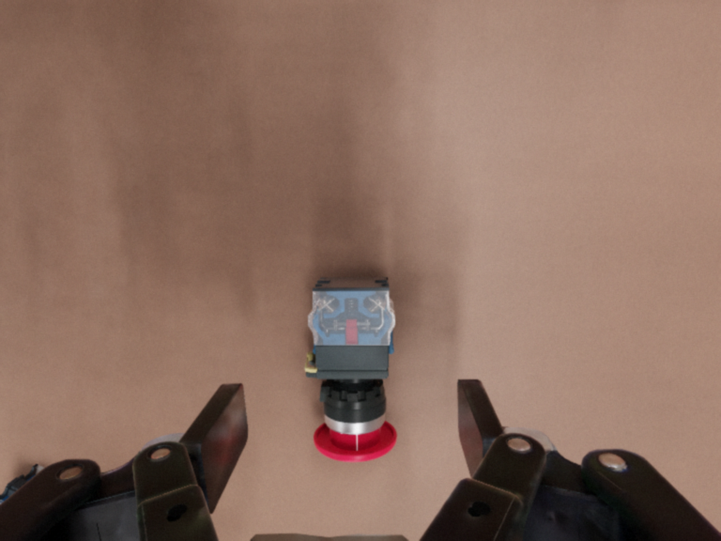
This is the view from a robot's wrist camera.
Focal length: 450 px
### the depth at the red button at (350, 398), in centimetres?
19.7

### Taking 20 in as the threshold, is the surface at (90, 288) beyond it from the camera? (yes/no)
no

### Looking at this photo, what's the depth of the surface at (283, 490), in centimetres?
24.5

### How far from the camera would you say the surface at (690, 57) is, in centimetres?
19.1

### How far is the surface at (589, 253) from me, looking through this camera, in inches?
8.3

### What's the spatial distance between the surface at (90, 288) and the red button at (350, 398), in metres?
0.139

